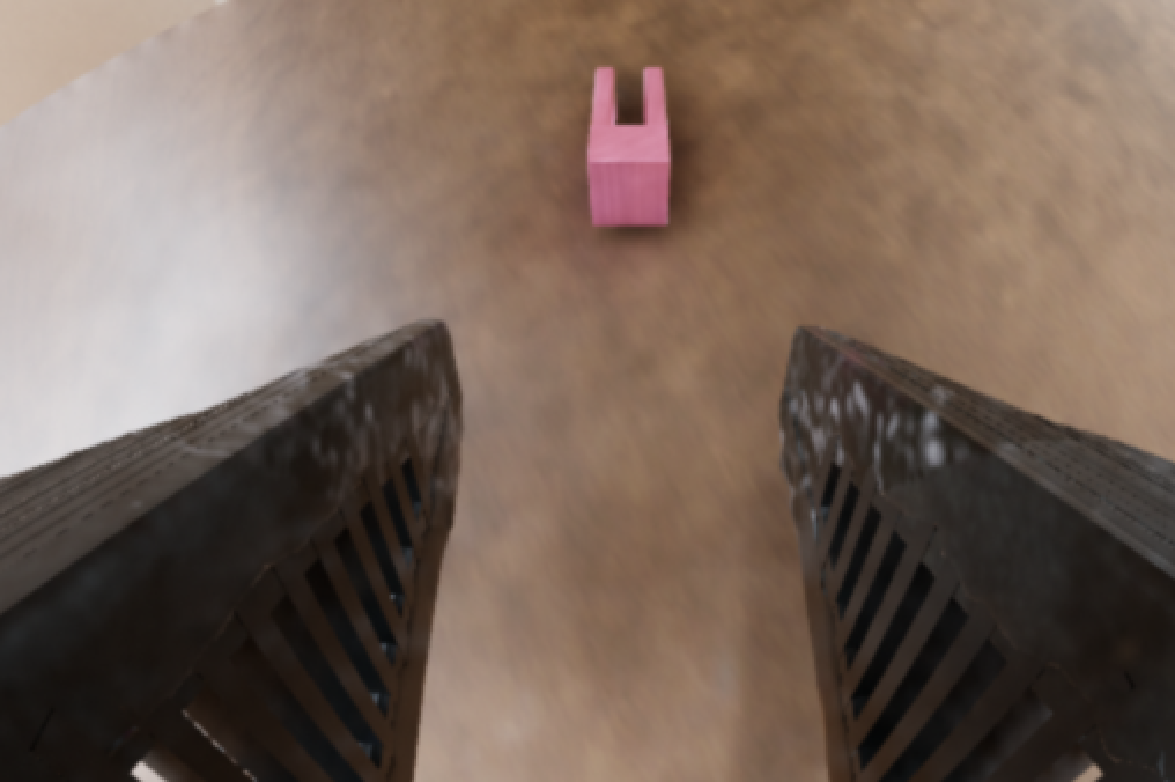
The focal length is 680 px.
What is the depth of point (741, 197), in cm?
14.1
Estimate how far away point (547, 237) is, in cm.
13.7
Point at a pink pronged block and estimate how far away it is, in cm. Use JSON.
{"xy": [614, 176], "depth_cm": 12.5}
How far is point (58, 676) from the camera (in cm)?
1.6
